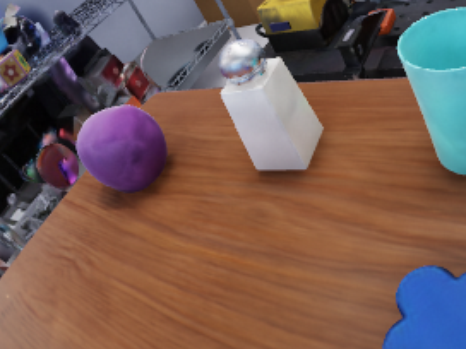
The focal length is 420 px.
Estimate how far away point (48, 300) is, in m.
0.242
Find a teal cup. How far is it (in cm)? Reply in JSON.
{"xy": [458, 105], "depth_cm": 15.4}
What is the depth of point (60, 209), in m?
0.327
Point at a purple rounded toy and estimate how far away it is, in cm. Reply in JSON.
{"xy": [132, 146], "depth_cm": 27.2}
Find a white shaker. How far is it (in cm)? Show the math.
Location: (273, 108)
Edges: (236, 41), (300, 169)
Size in the image = √((300 - 236)² + (169 - 41)²) = 143 px
True size ≈ 8.0 cm
Distance from the camera = focal length · true size / size in the image = 420 · 8.0 / 143 = 23.5 cm
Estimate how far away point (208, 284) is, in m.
0.203
